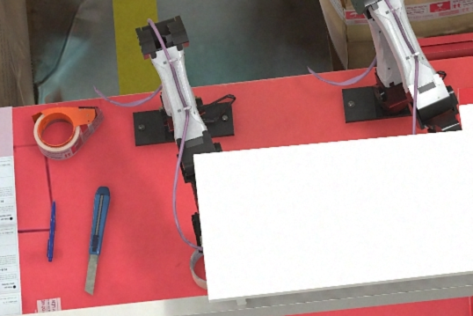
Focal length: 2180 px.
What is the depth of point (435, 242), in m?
3.57
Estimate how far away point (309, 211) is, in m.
3.61
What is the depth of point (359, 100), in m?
4.53
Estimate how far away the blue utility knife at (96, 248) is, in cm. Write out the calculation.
Physical span ≈ 23.4 cm
Opposite edges: (91, 294), (103, 186)
Apparent span = √((103 − 91)² + (294 − 186)²) = 109 px
Distance from the camera = focal length × physical span / apparent span = 2180 × 23.4 / 109 = 468.0 cm
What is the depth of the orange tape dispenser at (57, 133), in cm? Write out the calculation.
Physical span ≈ 12.7 cm
Opposite edges: (34, 134), (93, 132)
Apparent span = √((93 − 34)² + (134 − 132)²) = 59 px
Distance from the camera = focal length × physical span / apparent span = 2180 × 12.7 / 59 = 469.3 cm
